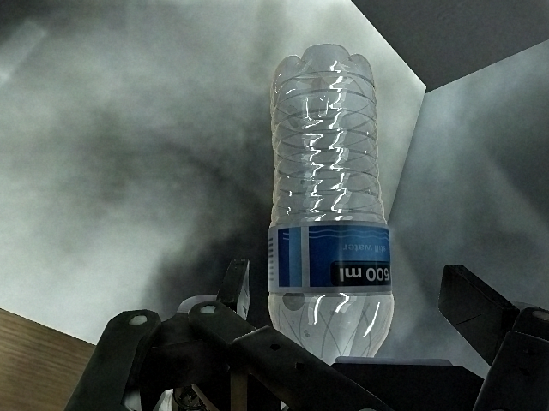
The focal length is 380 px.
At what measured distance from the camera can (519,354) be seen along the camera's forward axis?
8.9 cm

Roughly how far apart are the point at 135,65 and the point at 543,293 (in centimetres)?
23.0

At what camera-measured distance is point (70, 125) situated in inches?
6.95

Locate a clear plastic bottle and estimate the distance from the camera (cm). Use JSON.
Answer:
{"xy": [339, 111], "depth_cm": 19.2}

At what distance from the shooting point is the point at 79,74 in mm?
182

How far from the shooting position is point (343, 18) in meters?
0.296

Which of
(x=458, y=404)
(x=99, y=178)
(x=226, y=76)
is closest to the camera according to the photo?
(x=458, y=404)

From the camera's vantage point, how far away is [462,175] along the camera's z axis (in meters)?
0.256

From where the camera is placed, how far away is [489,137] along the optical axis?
0.256m

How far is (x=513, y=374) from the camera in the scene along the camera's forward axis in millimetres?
82

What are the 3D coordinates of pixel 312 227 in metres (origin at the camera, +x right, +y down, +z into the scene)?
(0.018, 0.010, 0.181)

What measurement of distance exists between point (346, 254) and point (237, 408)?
0.312ft

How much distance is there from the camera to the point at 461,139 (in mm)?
275

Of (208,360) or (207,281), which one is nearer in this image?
(208,360)

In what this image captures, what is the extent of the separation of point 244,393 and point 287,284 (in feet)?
0.302

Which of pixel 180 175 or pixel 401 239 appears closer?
pixel 180 175

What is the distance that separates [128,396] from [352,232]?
122 mm

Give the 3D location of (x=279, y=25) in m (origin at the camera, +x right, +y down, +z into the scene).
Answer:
(0.003, -0.122, 0.257)
